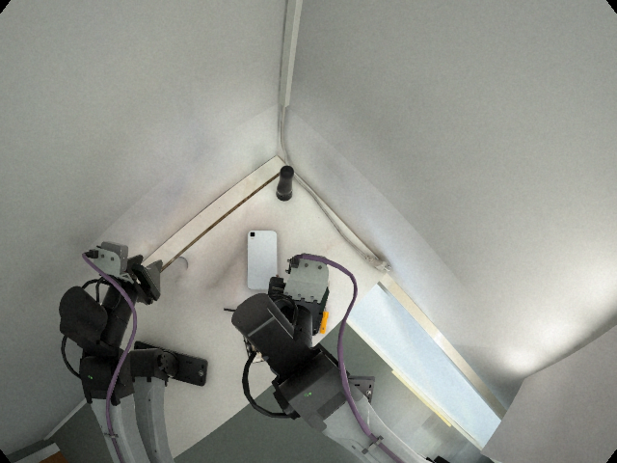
* **farther item, the grey power cord at (377, 264) vs the surface at (366, 417):** the grey power cord at (377, 264)
* **the surface at (266, 252) depth:** 63.9 centimetres
* **lens-to-black rounded cylinder at (284, 196) distance:** 66.9 centimetres
